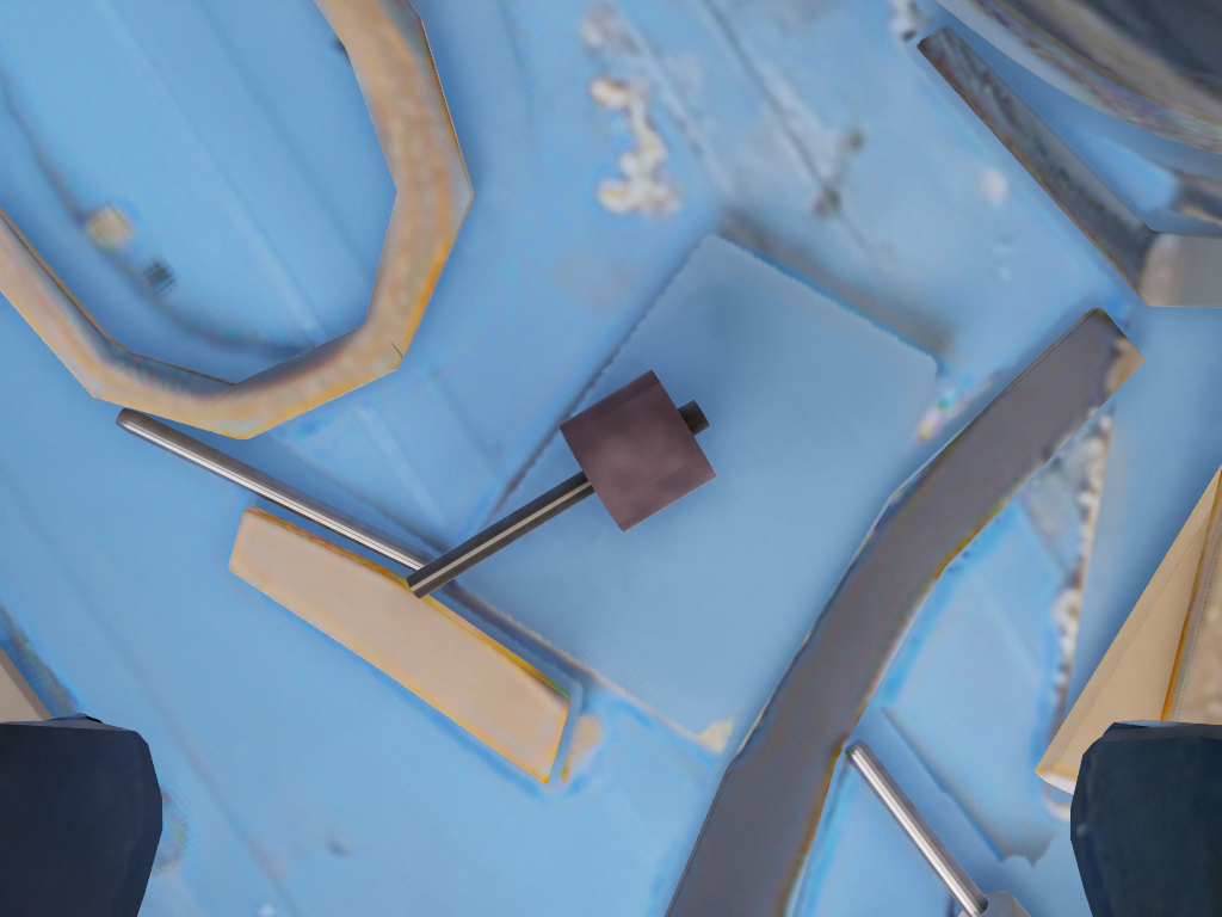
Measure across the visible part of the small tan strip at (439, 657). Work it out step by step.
Actual span ≈ 4.8 cm
Edges: (239, 522), (560, 739)
Apparent span = √((560 − 239)² + (739 − 522)²) = 387 px
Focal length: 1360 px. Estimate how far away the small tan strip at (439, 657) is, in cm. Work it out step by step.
Depth = focal length × actual span ÷ apparent span = 1360 × 4.8 ÷ 387 = 16.9 cm
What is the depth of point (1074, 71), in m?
0.16
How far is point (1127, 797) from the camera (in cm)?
10.0
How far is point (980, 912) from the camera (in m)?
0.17
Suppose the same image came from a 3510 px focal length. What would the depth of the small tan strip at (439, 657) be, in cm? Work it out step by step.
Depth = focal length × actual span ÷ apparent span = 3510 × 4.8 ÷ 387 = 43.5 cm
